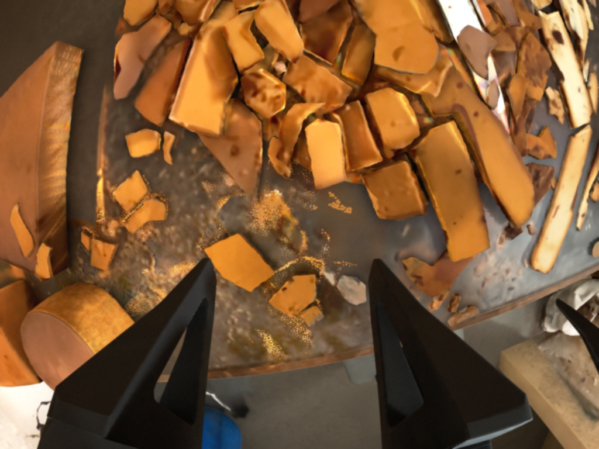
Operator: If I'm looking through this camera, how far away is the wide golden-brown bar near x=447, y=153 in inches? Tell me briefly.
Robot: 9.1 in from the camera.
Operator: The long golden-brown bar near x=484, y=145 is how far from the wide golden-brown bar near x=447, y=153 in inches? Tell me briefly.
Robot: Best guess: 1.6 in.
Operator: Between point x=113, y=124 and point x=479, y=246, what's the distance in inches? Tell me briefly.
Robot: Close to 15.0 in.
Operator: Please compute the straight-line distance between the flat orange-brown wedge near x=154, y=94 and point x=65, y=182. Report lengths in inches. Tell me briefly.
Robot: Straight line: 5.7 in.
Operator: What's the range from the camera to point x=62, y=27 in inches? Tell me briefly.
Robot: Roughly 9.1 in.
